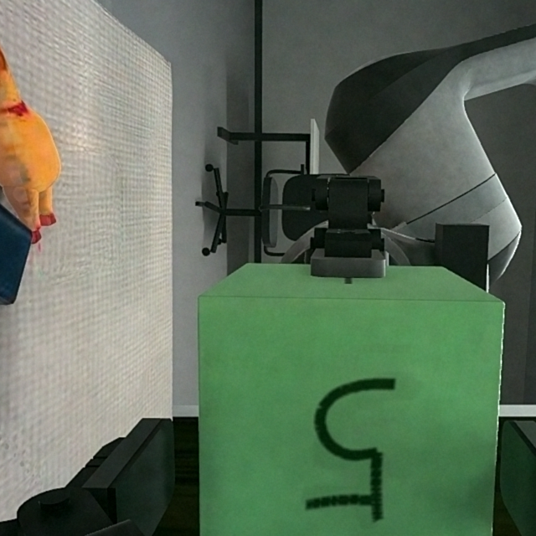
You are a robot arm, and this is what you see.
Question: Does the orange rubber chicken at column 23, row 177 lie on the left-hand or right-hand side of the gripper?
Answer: Left

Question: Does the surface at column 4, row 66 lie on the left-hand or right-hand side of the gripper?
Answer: Left

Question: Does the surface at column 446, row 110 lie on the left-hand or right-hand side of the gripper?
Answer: Right

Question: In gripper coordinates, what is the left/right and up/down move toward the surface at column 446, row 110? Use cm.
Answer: Right by 7.5 centimeters / up by 12.4 centimeters

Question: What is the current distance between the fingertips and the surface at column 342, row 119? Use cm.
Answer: 27.2 centimeters

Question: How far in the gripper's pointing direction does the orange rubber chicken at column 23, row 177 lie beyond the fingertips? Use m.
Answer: 0.259 meters

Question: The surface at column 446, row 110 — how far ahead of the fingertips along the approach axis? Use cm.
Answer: 24.3 centimeters

